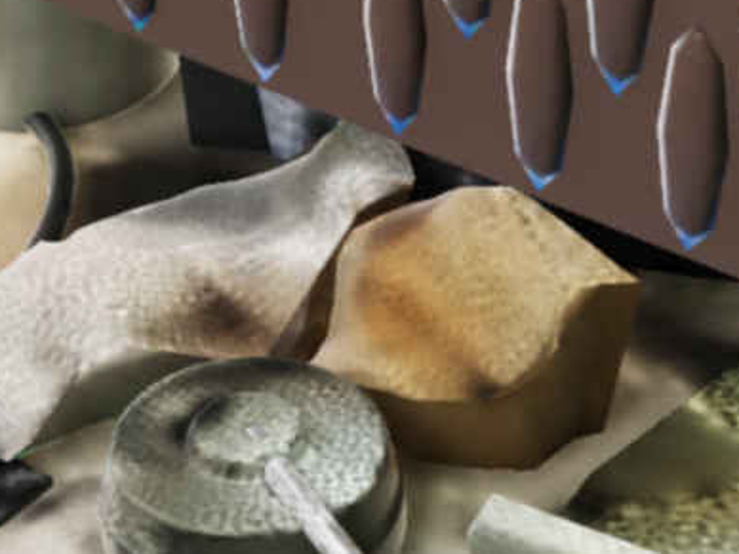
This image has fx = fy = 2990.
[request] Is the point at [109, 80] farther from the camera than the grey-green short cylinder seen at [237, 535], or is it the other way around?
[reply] the point at [109, 80]
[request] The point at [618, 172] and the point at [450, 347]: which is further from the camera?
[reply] the point at [450, 347]
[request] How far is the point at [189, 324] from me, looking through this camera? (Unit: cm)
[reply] about 81.0 centimeters
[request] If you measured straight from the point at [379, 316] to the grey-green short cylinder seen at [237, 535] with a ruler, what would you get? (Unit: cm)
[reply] about 9.5 centimeters
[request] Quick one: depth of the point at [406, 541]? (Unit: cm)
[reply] about 77.8 centimeters
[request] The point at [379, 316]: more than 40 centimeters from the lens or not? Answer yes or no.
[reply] yes
